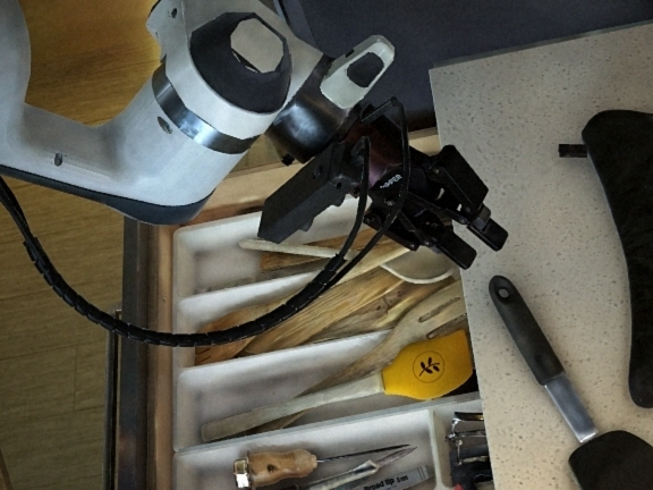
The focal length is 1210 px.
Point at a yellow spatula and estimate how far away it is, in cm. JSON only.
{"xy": [443, 371], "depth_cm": 125.7}
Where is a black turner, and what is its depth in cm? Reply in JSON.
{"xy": [639, 466], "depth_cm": 103.2}
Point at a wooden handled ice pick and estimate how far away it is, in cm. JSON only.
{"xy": [256, 472], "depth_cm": 126.0}
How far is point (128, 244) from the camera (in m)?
1.347
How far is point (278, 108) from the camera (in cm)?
94.4
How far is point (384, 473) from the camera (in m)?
1.270
